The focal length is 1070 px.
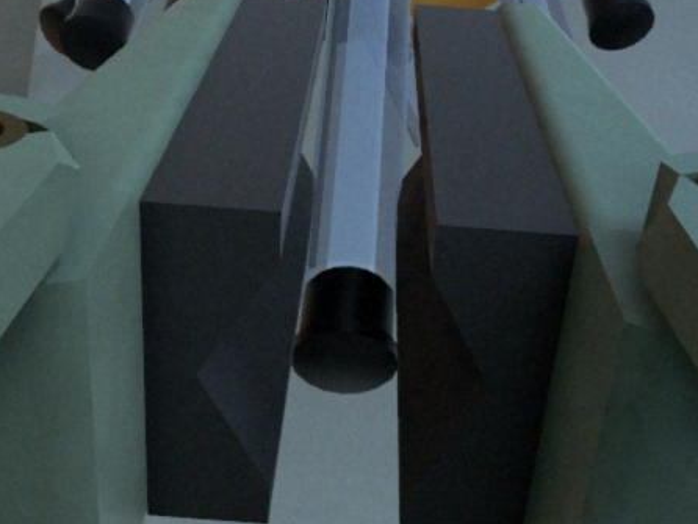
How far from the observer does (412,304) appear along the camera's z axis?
0.083m

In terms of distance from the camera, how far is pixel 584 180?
2.40 inches

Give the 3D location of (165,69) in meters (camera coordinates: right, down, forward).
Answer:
(-0.013, -0.013, 0.074)

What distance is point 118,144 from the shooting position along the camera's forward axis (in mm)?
60

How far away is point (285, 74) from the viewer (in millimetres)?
78

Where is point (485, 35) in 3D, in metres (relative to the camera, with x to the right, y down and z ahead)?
(0.012, -0.019, 0.092)

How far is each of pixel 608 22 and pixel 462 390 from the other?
0.343 feet

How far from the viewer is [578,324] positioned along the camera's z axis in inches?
2.15

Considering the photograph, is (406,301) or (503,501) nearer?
(503,501)

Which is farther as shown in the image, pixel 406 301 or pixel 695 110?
pixel 695 110

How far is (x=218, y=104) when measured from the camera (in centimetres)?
7.1

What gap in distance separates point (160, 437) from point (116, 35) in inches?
4.00

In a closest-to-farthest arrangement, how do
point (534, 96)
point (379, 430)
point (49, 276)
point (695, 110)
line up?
1. point (49, 276)
2. point (534, 96)
3. point (695, 110)
4. point (379, 430)

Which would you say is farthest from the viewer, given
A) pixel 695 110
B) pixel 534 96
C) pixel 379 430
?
pixel 379 430

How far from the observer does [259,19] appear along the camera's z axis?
9.1cm

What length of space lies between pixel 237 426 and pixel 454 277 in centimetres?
1.6

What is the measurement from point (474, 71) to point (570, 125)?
0.049ft

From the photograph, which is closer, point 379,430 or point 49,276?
point 49,276

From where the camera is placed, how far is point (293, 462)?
462 millimetres

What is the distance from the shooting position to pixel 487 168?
0.064 m

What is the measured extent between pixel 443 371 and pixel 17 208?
0.119ft

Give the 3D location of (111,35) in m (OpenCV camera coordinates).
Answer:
(-0.034, -0.032, 0.152)

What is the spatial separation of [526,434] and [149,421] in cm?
2.2
